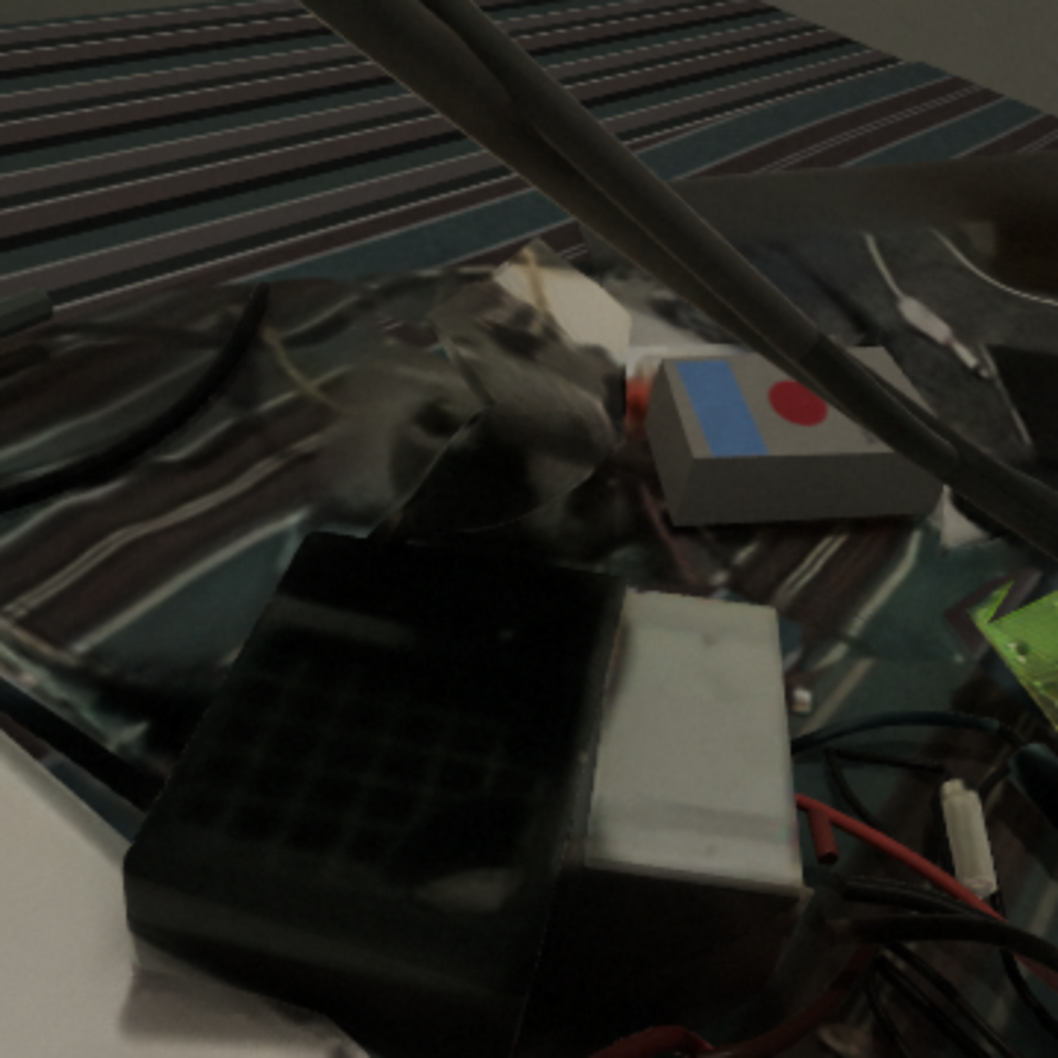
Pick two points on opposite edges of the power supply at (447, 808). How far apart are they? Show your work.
True size ≈ 12.6 cm
Edge pixels: (173, 767), (801, 862)
Size in the image = √((801 - 173)² + (862 - 767)²) = 635 px
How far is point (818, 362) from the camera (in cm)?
11.7
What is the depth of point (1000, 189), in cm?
69.5
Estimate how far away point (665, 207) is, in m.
0.107
